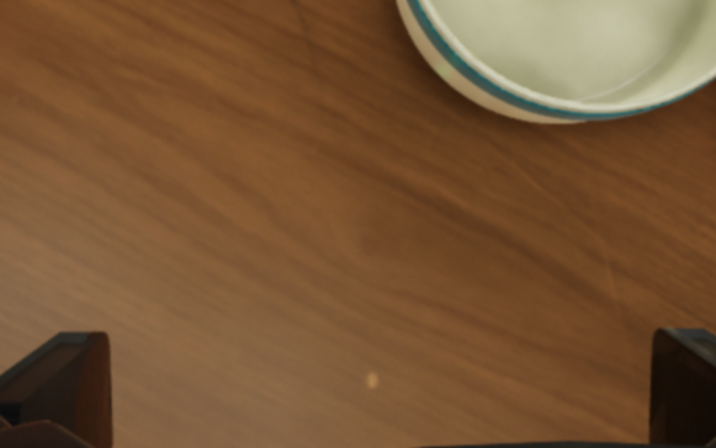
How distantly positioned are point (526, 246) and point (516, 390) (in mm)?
52

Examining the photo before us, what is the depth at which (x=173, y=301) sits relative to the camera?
0.314m

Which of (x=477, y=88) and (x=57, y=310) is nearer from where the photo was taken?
(x=477, y=88)

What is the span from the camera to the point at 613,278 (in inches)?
12.67

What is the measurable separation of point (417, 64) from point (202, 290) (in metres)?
0.112

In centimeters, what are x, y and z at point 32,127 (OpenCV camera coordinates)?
(-11.6, -3.4, 31.2)

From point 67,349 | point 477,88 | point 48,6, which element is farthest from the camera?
point 48,6

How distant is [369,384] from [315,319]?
0.030m

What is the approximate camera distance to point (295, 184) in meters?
0.316

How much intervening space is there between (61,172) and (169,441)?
10.3 centimetres

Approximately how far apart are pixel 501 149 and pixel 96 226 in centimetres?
14.8

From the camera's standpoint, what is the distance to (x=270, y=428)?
0.316m

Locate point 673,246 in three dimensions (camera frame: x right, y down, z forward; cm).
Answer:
(11.5, 0.8, 32.3)

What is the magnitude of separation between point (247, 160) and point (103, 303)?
0.072 meters

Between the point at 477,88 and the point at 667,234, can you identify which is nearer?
the point at 477,88

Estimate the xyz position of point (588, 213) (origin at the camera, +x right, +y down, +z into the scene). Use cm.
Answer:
(8.4, -0.4, 32.1)

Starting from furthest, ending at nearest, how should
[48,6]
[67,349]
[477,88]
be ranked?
[48,6] > [477,88] > [67,349]

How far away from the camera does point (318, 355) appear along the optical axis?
1.040ft

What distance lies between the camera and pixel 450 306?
31.9 centimetres

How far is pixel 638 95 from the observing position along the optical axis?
30.5 cm

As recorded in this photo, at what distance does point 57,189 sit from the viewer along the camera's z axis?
0.312 metres

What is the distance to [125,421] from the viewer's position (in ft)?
1.030
